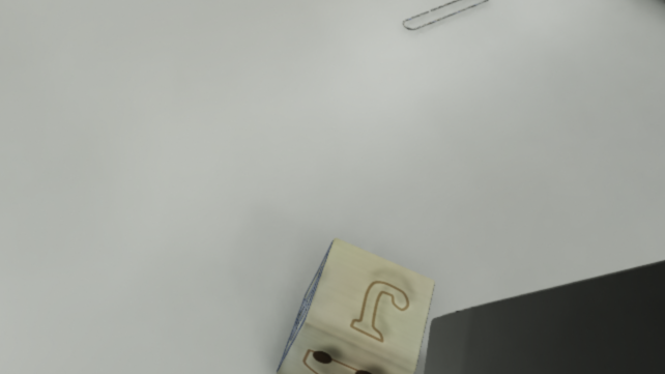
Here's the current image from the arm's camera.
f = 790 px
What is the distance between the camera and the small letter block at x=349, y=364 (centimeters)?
~20.2 cm.
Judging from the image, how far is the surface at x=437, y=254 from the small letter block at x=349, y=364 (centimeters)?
~7.2 cm.
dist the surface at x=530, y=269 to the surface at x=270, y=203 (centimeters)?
~8.8 cm.
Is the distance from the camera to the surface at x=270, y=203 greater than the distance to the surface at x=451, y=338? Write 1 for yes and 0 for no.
1
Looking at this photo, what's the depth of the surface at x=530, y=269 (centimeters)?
~27.1 cm.
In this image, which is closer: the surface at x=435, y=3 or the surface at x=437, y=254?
The surface at x=437, y=254.
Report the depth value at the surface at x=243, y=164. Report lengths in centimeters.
~26.2 cm.
